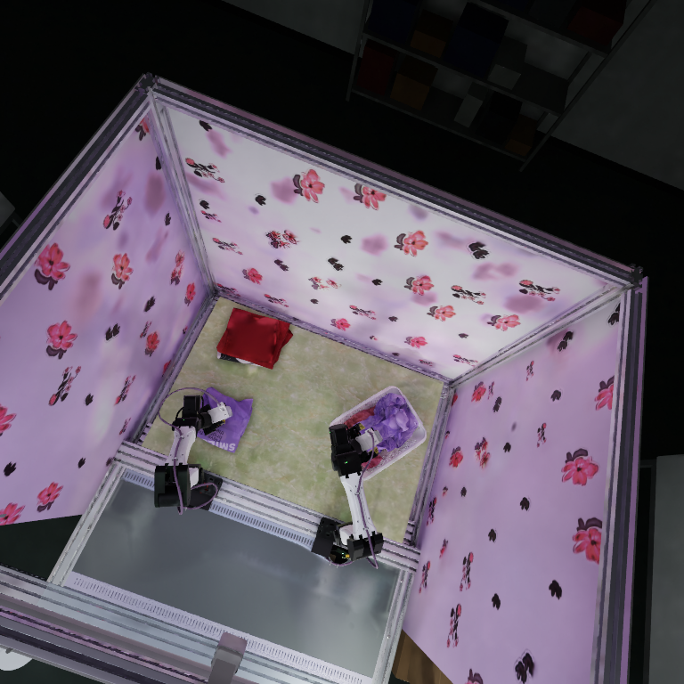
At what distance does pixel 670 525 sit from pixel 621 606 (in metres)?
1.485

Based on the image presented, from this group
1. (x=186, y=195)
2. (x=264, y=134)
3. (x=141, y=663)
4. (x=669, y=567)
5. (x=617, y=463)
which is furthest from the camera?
(x=669, y=567)

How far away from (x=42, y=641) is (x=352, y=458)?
80.7cm

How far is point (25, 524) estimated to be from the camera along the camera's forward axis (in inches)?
81.55

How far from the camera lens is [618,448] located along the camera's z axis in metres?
0.796

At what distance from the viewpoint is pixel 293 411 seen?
5.608 feet

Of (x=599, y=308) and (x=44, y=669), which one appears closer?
(x=599, y=308)

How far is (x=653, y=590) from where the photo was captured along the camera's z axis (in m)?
1.737

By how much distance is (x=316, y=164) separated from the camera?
0.934 meters

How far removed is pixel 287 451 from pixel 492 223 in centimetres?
116.7

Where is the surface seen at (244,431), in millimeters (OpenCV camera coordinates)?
(-394, 361, 1633)

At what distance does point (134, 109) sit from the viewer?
877mm

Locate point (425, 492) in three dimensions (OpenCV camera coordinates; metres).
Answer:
(0.359, 0.651, 1.743)

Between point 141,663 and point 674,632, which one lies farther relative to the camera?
point 674,632

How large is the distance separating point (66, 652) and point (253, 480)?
1.039 meters

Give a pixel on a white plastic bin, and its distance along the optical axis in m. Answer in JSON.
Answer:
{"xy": [419, 437], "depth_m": 1.675}

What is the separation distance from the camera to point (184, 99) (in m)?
0.918

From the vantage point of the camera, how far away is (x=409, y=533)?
164.7 centimetres
